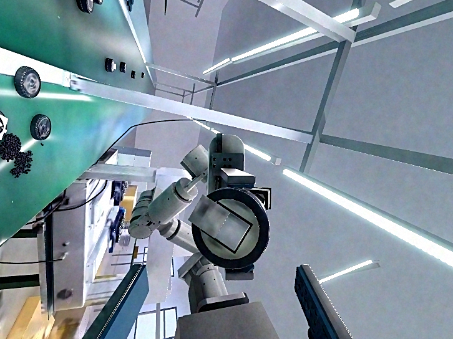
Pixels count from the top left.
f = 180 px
lateral/vertical alignment correction for pixel 210,152
[mm]
17 mm to the left and 61 mm up
Where do I need to move, side to side and up and down, to be pointing at pixel 242,162? [mm]
22 mm to the right and 52 mm up
How far to the side of the end effector does pixel 188,185 lie? [mm]
91 mm to the left
How far ahead of your fingertips is pixel 242,162, counting only the way the gripper faces? [mm]
112 mm
What is the remaining forward travel for the fingers to reach pixel 188,185? [mm]
316 mm
please estimate depth for pixel 210,152
[mm]
227 mm
